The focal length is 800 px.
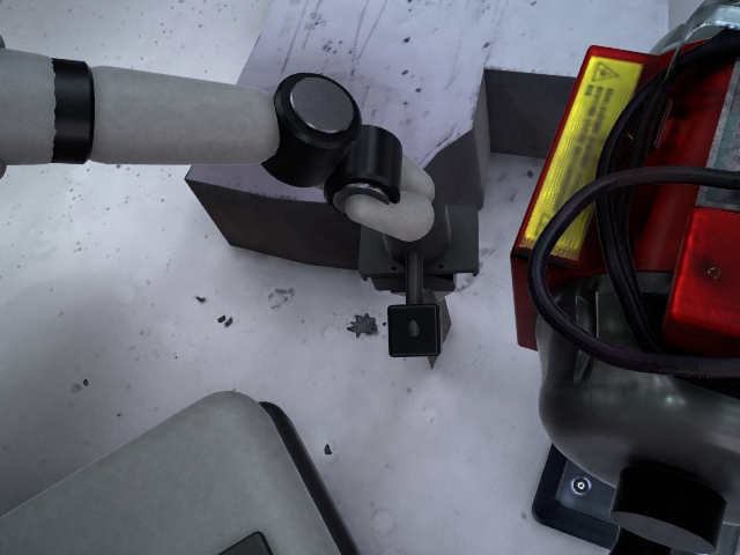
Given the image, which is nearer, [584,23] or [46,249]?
[584,23]

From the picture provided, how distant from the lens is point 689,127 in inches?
13.23

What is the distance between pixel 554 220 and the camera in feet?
1.00

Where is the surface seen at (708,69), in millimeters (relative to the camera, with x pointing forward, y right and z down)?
(348, 146, -90)

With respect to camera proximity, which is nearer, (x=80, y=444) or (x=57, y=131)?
(x=57, y=131)

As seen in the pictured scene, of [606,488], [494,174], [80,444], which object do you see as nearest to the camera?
[606,488]

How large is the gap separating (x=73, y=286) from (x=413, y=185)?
1.762 feet

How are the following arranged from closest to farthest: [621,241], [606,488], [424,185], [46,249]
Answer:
[621,241] → [424,185] → [606,488] → [46,249]

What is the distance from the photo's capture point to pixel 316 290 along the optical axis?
0.92 meters

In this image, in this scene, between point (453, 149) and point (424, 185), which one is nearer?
point (424, 185)

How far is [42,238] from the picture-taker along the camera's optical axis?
3.372 feet

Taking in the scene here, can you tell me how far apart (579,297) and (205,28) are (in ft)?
3.14

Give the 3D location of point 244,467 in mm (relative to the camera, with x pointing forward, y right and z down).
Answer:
(630, -98, 149)

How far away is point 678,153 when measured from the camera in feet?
1.09

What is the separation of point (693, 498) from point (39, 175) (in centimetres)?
98.1

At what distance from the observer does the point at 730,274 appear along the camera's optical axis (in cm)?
27.2

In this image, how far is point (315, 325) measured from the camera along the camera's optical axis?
2.941 feet

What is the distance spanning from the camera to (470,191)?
88.5 centimetres

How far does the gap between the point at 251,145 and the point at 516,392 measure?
0.42 m

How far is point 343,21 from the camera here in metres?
0.91

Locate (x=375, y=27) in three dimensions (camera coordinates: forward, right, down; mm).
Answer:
(894, 6, -278)

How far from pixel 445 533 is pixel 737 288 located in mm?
554

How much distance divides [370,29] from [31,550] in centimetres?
61.6
